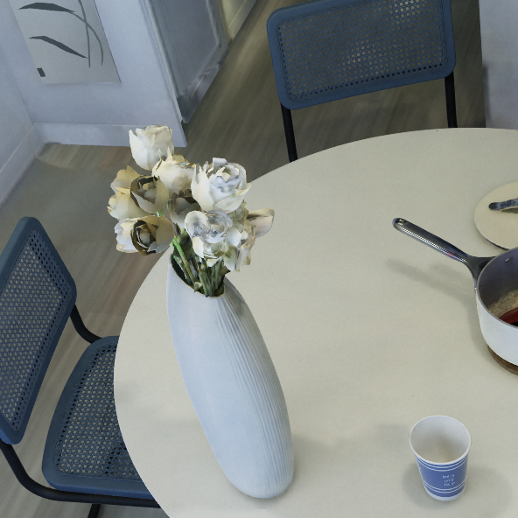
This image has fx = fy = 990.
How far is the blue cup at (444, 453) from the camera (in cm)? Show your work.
Real size ≈ 13.0 cm
Endpoints: (431, 415), (459, 496)
Apparent size = √((459 − 431)² + (496 − 415)²) = 86 px
Depth = focal length × real size ÷ apparent size = 990 × 13.0 ÷ 86 = 149.7 cm
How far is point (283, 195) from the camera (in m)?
2.098
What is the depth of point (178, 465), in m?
1.658
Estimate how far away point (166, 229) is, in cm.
117.2
